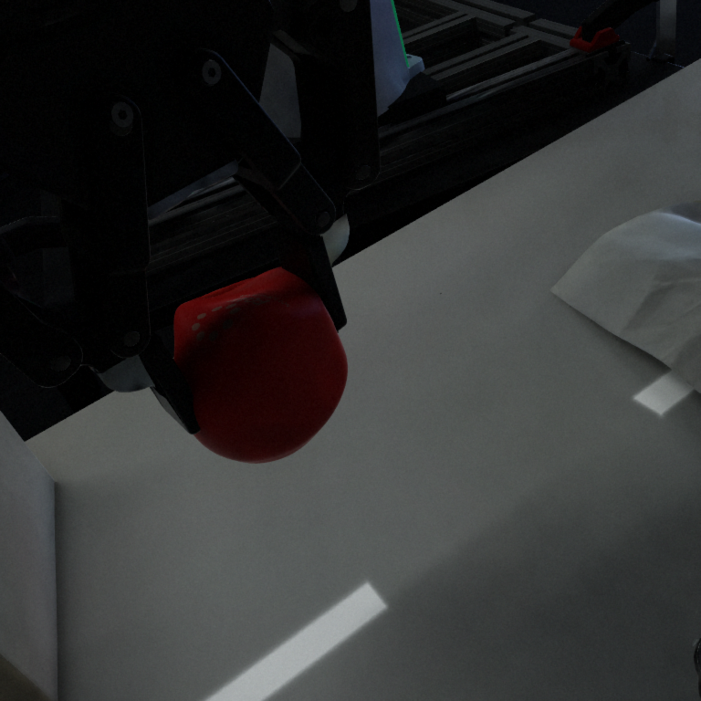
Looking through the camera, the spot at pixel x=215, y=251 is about 611 mm away.
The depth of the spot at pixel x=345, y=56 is 204 mm.
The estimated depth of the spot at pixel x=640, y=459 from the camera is 302 mm.
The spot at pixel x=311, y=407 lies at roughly 229 mm from the camera.
